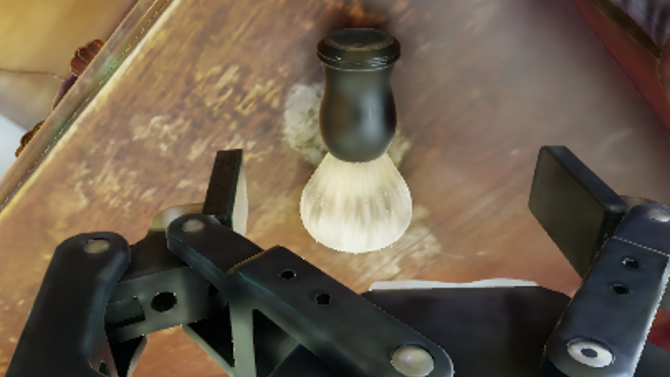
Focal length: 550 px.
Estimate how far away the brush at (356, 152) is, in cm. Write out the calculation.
Physical span ≈ 10.3 cm
Endpoints: (356, 28), (356, 252)
Span in the image = 252 - 28 = 224 px
Depth = focal length · physical span / span in the image = 550 · 10.3 / 224 = 25.3 cm
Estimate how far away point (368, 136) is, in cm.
24.1
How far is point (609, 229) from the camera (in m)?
0.129
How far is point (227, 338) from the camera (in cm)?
11.8
